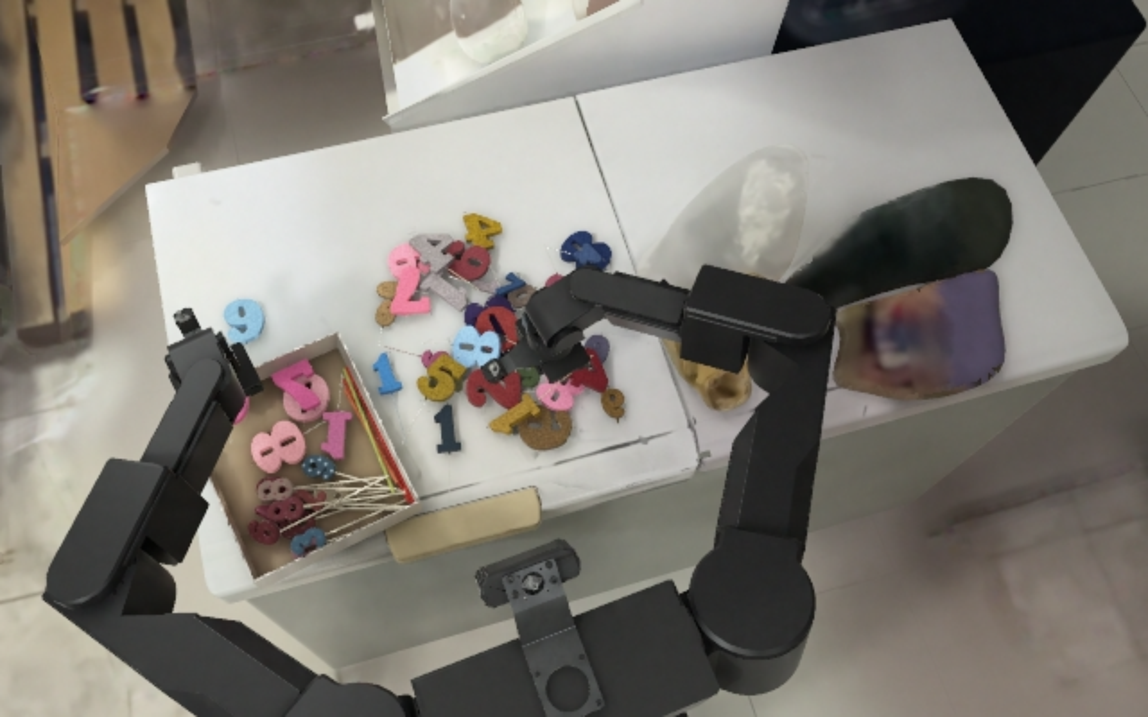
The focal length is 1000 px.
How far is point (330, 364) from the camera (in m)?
1.504
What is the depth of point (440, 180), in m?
1.653
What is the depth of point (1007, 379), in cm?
156.6
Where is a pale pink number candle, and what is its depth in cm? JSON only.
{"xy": [289, 407], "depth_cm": 145.9}
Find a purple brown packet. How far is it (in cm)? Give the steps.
Pixel: (890, 345)
Opposite edges: (834, 368), (1000, 322)
Size in the image = sqrt((1000 - 834)^2 + (368 - 322)^2) = 172 px
Actual size: about 28.3 cm
Depth = focal length * actual size / size in the image = 1000 * 28.3 / 172 = 164.5 cm
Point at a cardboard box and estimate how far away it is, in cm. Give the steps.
Pixel: (260, 565)
Opposite edges: (217, 497), (379, 420)
Size in the image = sqrt((379 - 217)^2 + (497 - 420)^2) = 179 px
Actual size: about 24.7 cm
Depth = focal length * actual size / size in the image = 1000 * 24.7 / 179 = 138.0 cm
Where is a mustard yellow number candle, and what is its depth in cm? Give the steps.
Pixel: (510, 420)
Opposite edges: (491, 430), (538, 401)
Size in the image = sqrt((538 - 491)^2 + (430 - 401)^2) = 55 px
Actual size: about 8.0 cm
Depth = focal length * actual size / size in the image = 1000 * 8.0 / 55 = 145.5 cm
